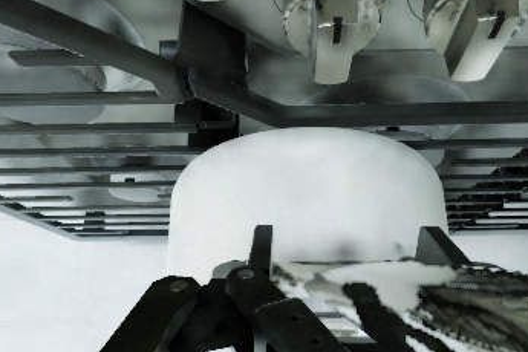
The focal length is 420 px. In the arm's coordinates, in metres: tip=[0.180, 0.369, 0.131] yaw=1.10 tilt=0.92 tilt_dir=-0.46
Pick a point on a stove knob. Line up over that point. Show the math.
Stove knob: pixel (467, 8)
Spot straight below the gripper: (336, 80)
Offset right in the picture ~ 0.049 m
Offset up in the picture ~ 0.027 m
Picture right, in the arm's axes = (cos(yaw), sin(yaw)) = (cos(1.10), sin(1.10)) = (0.454, 0.891)
Picture up, in the arm's axes = (-sin(yaw), cos(yaw)) = (-0.891, 0.454)
Move = offset right * picture right + offset up * picture up = 0.049 * (0.454, 0.891) + 0.027 * (-0.891, 0.454) = (-0.002, 0.056) m
Goal = tip + move = (0.180, 0.369) + (-0.002, 0.056) = (0.178, 0.425) m
Length of the move = sqrt((-0.002)**2 + 0.056**2) = 0.056 m
Lined up to begin with (within 0.02 m)? 0.056 >= 0.02, so no
